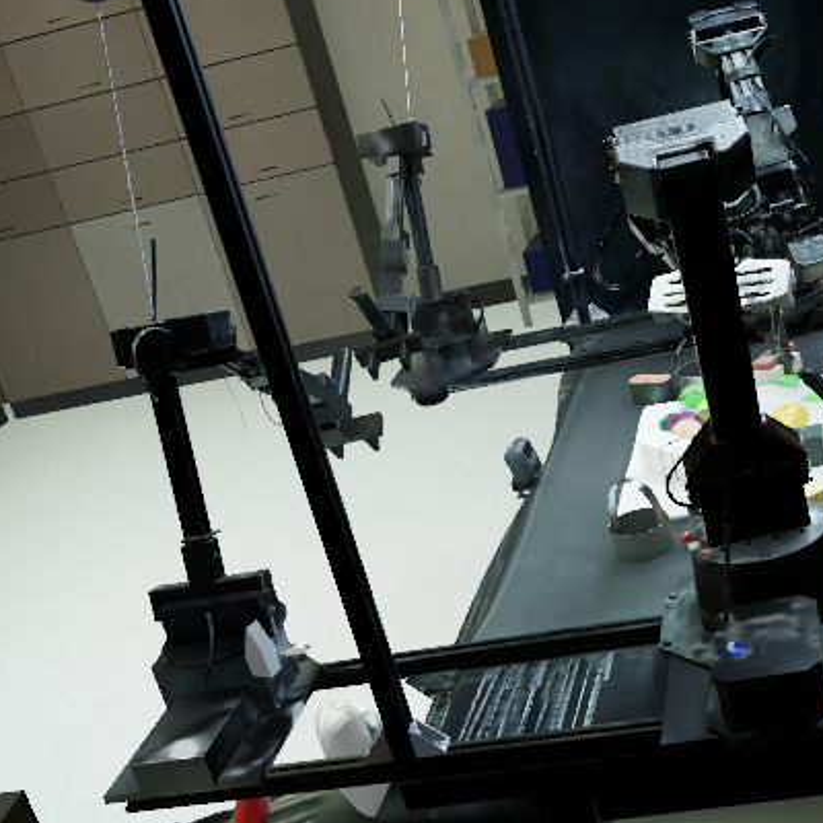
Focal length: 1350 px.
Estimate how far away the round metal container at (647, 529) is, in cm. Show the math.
Actual size ~ 9.0 cm
Edge pixels: (627, 477), (648, 561)
Size in the image = sqrt((648 - 627)**2 + (561 - 477)**2) = 87 px
Depth = focal length * actual size / size in the image = 1350 * 9.0 / 87 = 139.7 cm
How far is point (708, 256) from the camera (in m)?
0.985
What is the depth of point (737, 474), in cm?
113.0
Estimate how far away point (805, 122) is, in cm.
213.1
